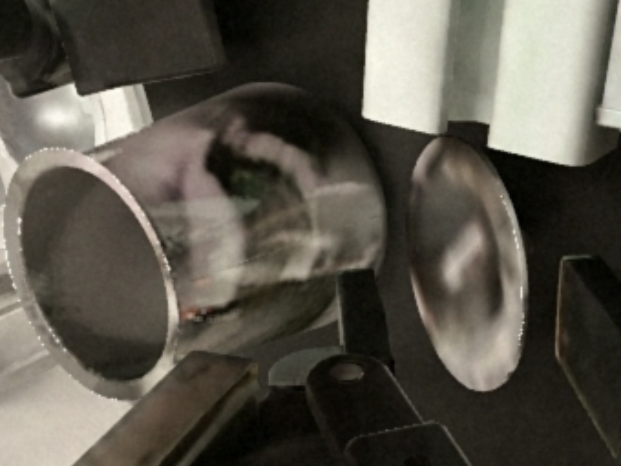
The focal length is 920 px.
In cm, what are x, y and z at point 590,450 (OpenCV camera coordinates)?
(6.4, 5.0, 20.6)

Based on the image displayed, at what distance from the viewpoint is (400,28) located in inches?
5.64

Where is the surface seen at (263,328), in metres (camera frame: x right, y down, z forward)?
(-0.010, 0.021, 0.200)

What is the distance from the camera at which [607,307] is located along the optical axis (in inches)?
5.74

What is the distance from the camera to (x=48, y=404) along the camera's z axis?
66.2cm

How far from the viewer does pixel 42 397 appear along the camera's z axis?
2.163 ft

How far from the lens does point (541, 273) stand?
20.1 cm

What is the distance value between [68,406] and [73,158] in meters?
0.534

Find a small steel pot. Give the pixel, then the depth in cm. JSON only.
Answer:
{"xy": [216, 245], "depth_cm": 18.1}

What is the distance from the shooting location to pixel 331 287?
0.684 feet

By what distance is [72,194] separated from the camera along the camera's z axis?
20.8 centimetres

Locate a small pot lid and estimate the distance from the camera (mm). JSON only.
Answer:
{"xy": [464, 190], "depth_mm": 188}

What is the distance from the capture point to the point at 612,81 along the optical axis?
12.7 centimetres
